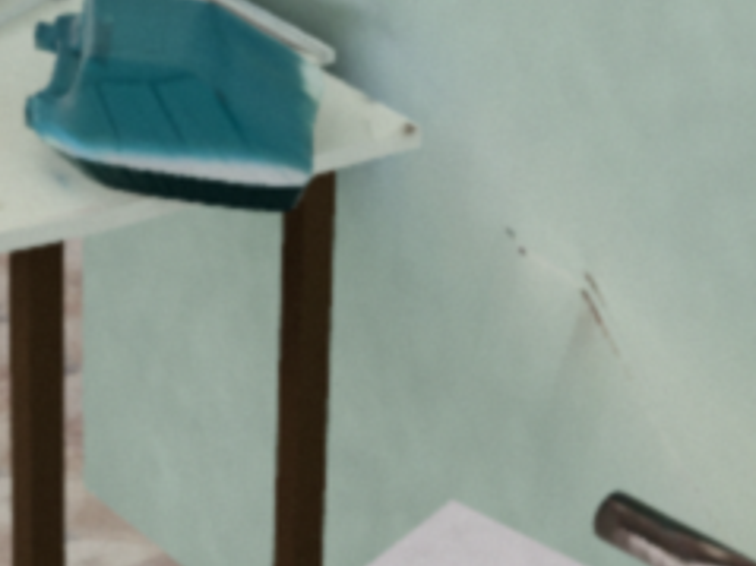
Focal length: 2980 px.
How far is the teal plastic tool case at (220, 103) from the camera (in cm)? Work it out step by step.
Real span ≈ 24.0 cm
Opposite edges: (51, 78), (316, 118)
Span in the image = sqrt((316 - 51)^2 + (118 - 78)^2) = 268 px
Depth = focal length * real span / span in the image = 2980 * 24.0 / 268 = 266.9 cm
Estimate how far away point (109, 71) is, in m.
2.590
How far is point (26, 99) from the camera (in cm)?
260.8
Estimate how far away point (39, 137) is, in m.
2.563
